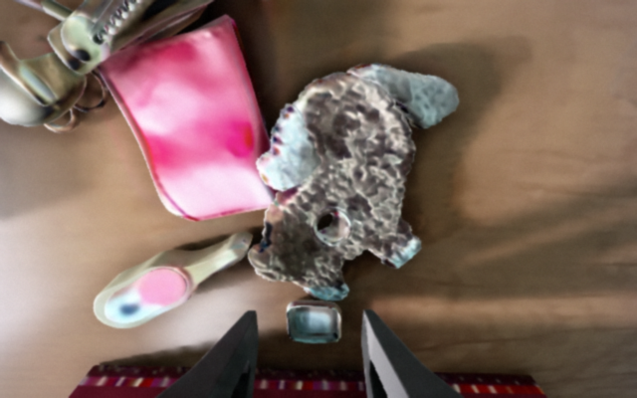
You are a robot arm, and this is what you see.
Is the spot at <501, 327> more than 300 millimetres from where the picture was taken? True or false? False
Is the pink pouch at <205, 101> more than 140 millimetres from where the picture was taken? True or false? False
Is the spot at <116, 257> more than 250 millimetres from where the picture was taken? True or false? False
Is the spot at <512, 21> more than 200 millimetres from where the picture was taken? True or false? False
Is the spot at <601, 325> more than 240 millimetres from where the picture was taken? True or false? False
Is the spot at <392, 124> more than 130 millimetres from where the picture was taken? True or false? False
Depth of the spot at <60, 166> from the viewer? It's roughly 99 millimetres from the lens.
